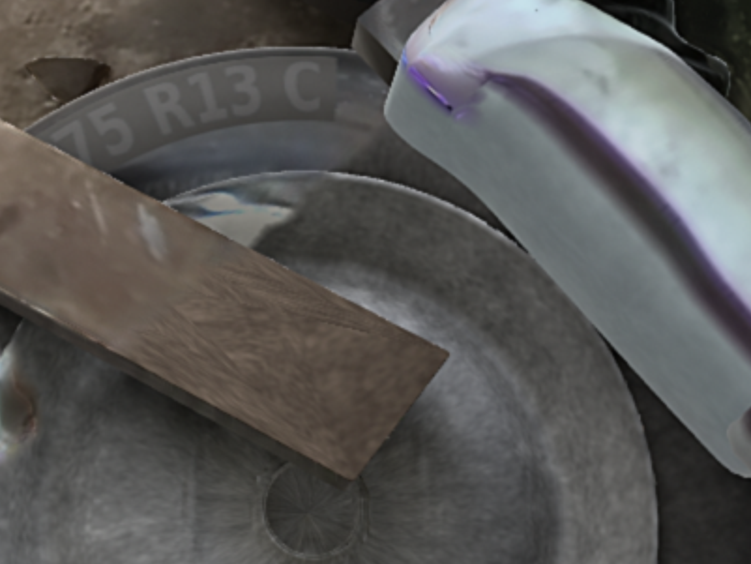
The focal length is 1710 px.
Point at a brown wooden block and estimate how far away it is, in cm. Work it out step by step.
Pixel: (90, 240)
Opposite edges: (113, 365), (193, 219)
Size in the image = √((193 − 113)² + (365 − 219)²) = 166 px
Actual size ≈ 9.0 cm
Depth = focal length × actual size / size in the image = 1710 × 9.0 / 166 = 92.7 cm
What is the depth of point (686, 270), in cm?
55.0
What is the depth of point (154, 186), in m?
0.988
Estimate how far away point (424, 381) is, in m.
0.920
